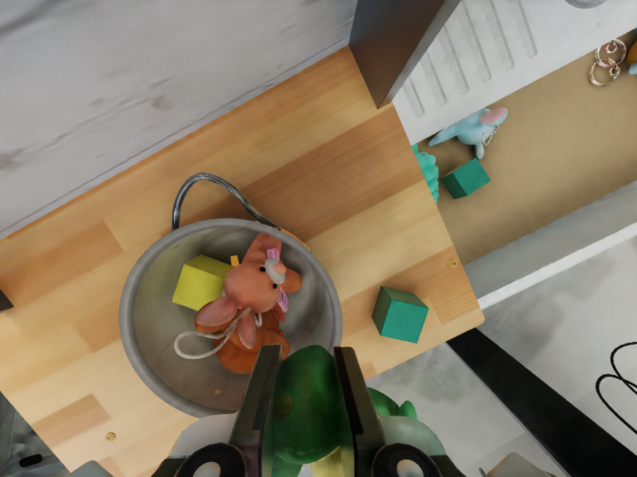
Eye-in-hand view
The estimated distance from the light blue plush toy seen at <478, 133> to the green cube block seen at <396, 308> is 0.214 m.
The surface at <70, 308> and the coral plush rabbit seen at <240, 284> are 0.172 m apart.
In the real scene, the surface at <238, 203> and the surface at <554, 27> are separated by 0.265 m, point to point.
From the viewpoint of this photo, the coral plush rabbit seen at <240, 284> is 0.149 m away.
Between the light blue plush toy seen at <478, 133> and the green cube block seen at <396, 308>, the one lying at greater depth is the light blue plush toy.
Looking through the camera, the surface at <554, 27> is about 0.188 m away.
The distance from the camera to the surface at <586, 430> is 0.385 m.
